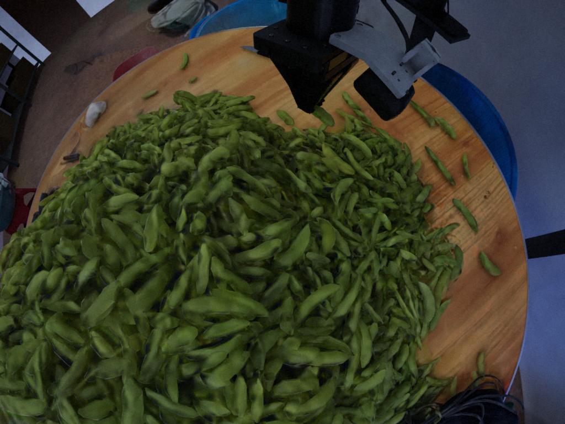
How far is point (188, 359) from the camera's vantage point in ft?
0.496

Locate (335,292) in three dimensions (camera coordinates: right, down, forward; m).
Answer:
(0.049, 0.073, 0.221)

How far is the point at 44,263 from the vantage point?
144 mm

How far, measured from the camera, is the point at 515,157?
0.352m

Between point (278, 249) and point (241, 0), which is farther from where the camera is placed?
point (241, 0)

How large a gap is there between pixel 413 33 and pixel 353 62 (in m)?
0.508

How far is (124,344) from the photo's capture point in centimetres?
13.6

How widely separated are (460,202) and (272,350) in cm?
32.4

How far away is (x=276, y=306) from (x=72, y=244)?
18.8 cm

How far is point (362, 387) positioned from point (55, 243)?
0.308m

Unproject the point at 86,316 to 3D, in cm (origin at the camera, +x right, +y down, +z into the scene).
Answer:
(-14.2, 7.6, 13.5)

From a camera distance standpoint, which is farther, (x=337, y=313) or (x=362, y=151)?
(x=362, y=151)

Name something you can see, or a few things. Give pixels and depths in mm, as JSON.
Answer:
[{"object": "green pod", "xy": [328, 230], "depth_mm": 251}]

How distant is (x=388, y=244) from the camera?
0.937ft

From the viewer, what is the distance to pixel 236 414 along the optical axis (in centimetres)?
14.2

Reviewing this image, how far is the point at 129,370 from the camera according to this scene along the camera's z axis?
0.401 feet

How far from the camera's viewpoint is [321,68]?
0.542 feet

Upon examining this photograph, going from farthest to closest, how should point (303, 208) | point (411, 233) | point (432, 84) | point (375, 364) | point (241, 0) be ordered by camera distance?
point (241, 0) → point (432, 84) → point (411, 233) → point (303, 208) → point (375, 364)
